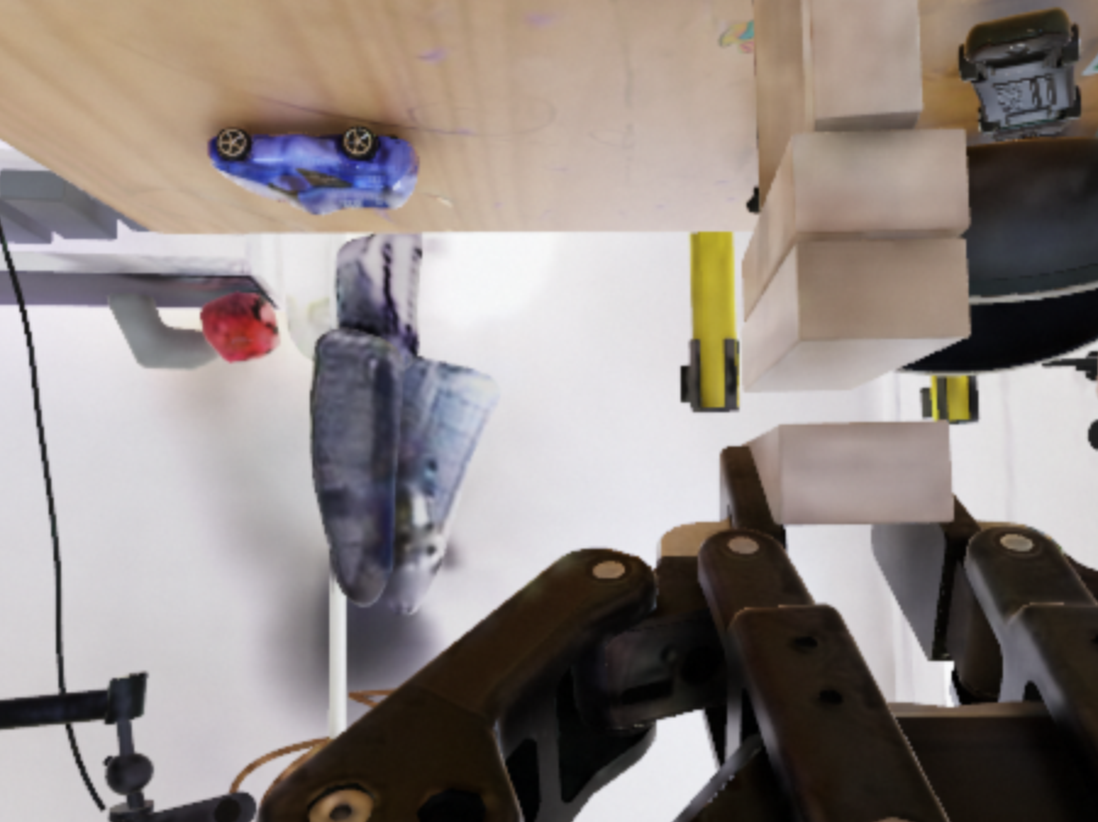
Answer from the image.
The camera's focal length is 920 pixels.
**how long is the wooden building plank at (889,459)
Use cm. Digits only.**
3.0

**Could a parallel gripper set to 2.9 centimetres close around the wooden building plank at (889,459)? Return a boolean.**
True

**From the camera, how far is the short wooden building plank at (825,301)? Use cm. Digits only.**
13.3

